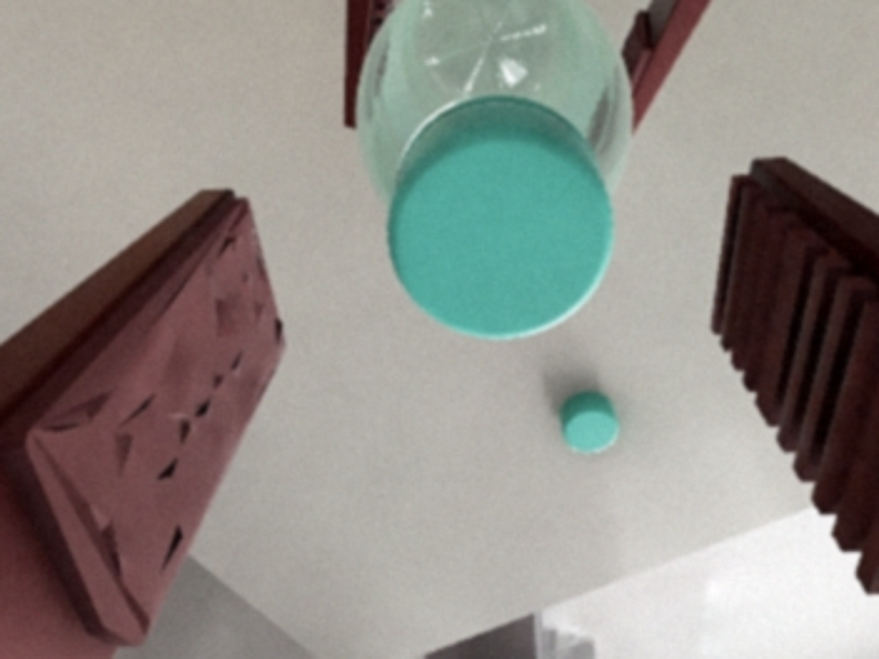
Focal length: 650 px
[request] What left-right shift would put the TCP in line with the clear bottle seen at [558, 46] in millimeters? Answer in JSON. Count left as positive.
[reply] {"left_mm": -12}
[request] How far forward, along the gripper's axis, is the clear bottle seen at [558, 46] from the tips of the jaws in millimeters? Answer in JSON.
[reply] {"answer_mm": 50}
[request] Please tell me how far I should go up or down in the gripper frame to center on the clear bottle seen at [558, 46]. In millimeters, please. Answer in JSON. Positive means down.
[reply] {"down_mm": -18}
